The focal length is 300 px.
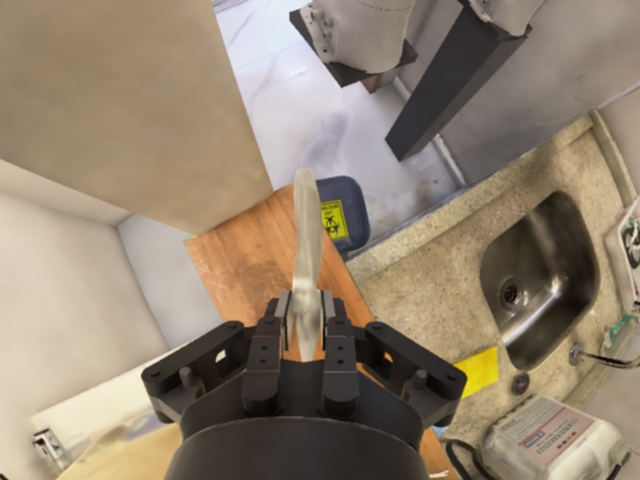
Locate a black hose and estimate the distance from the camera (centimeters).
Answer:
(466, 478), 32.0 centimeters

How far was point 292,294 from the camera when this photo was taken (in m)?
0.185

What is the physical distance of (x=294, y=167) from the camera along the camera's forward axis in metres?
1.384

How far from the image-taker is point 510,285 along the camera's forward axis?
704 millimetres

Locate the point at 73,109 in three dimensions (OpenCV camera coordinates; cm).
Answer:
(-6.9, -3.7, 5.8)

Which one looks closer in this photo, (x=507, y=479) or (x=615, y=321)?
(x=507, y=479)

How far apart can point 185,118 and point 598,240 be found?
88.8 cm

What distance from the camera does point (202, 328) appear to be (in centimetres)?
128.3

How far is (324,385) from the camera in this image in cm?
9.0

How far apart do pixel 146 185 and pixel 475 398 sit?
0.633m

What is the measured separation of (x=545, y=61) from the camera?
606mm

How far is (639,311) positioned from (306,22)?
2.659 feet

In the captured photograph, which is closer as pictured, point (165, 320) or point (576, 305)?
point (576, 305)

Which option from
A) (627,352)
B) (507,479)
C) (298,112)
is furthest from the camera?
(298,112)

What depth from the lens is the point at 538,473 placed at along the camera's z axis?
0.939ft

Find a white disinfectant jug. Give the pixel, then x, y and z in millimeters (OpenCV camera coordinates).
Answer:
[569, 440], at (422, 336, 297)

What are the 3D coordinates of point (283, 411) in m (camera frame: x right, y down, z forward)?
(-0.012, 0.057, 0.088)

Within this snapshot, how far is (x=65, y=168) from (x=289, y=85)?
156.9 centimetres

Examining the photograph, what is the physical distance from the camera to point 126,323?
1020 mm
